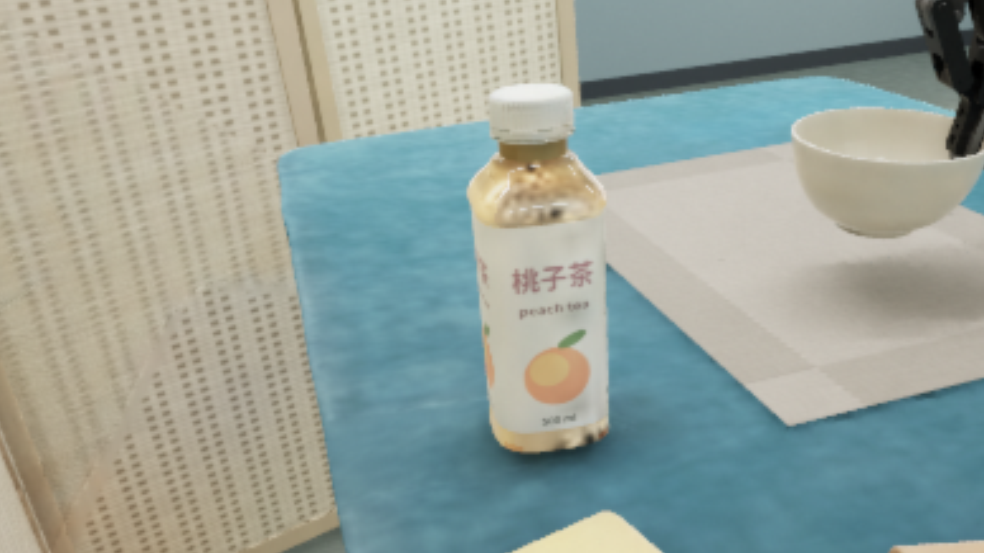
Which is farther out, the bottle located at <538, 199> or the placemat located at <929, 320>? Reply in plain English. Of the bottle located at <538, 199> and the placemat located at <929, 320>, the more distant from the viewpoint is the placemat.
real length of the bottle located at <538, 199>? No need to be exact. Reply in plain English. The length of the bottle located at <538, 199> is about 0.16 m.
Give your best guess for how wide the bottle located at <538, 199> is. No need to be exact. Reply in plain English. The true width of the bottle located at <538, 199> is 0.06 m.
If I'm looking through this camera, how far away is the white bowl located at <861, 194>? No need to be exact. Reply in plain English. In this image, the depth of the white bowl located at <861, 194> is roughly 0.55 m.
